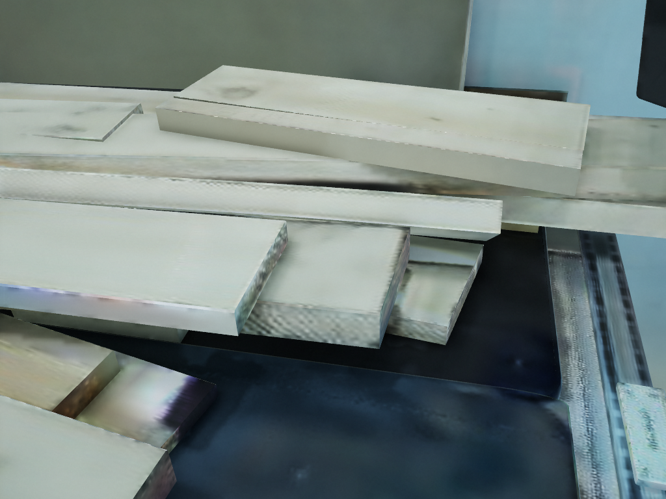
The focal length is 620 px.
The wooden board at column 419, row 101 has a depth from the camera of 36.0 cm.
Along the camera's viewing axis, pixel column 98, row 76 is 85.8 cm out.
The long pale board at column 64, row 117 and the wooden board at column 419, row 101 sit about 22.6 cm from each other.
Of the two, pixel column 485, row 84 and the long pale board at column 64, row 117, the farther is pixel column 485, row 84.
Pixel column 662, row 471 lies at roughly 23.3 cm from the camera.
In the real scene, pixel column 255, row 306 and pixel column 194, row 376 are separated by 5.5 cm, point to point.
The distance between the lens and pixel column 194, row 376 is 27.4 cm.
The depth of pixel column 543, row 95 is 63.9 cm.
